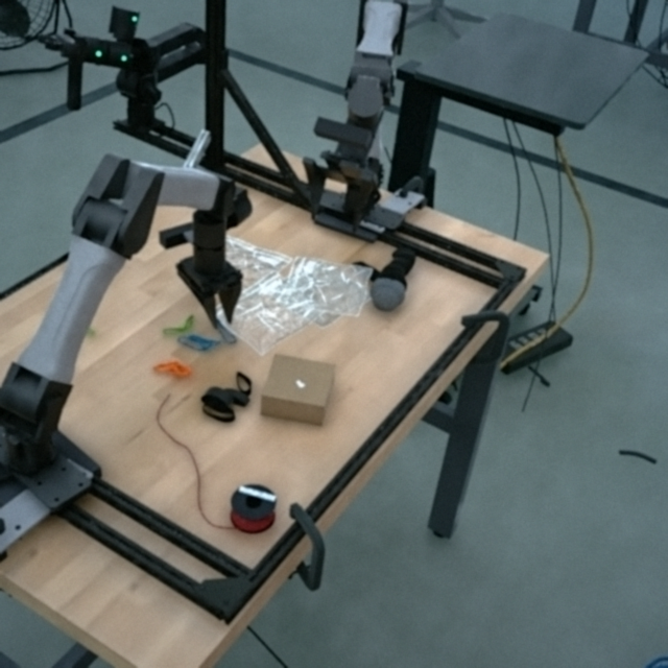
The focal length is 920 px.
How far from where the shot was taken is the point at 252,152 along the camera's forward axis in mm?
2173

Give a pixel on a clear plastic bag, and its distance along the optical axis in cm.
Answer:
[255,316], 165.4 cm

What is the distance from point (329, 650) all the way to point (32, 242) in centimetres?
193.6

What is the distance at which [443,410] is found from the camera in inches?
87.72

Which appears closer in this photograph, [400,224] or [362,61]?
[362,61]

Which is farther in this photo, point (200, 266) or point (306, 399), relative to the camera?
point (200, 266)

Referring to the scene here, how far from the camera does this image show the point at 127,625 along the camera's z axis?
3.844ft

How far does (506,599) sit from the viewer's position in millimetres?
2322

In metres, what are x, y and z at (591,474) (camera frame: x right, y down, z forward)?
(0.756, 0.413, 2.690)

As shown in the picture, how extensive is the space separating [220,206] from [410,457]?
1.381 meters

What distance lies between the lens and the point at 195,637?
1168 mm

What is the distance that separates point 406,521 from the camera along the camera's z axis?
249.0 cm

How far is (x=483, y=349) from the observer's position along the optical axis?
204.9cm

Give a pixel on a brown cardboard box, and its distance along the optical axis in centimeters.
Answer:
[295, 400], 145.7 centimeters

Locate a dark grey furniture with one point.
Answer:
[510,64]

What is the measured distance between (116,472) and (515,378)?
6.135 feet

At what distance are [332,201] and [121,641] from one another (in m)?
1.093

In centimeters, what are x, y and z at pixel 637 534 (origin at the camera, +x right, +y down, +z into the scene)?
(83.7, 55.5, 252.6)

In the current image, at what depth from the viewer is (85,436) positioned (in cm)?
141.8

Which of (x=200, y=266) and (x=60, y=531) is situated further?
(x=200, y=266)
